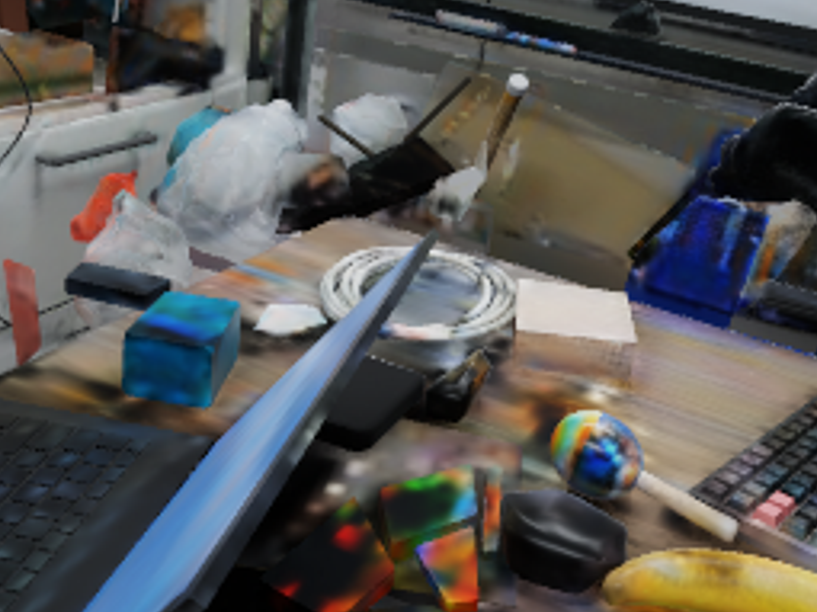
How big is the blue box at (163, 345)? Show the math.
Physical size ~ 8.0 cm
Edge pixels: (125, 339), (236, 357)
Size in pixels = sqrt((236 - 125)**2 + (357 - 339)**2) = 112 px
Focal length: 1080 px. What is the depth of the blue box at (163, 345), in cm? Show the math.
Distance = focal length * physical size / size in pixels = 1080 * 8.0 / 112 = 77.1 cm
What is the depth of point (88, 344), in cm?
77.2
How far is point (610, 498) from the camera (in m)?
0.663
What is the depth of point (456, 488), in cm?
64.2
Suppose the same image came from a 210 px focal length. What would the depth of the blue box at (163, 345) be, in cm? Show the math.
Distance = focal length * physical size / size in pixels = 210 * 8.0 / 112 = 15.0 cm
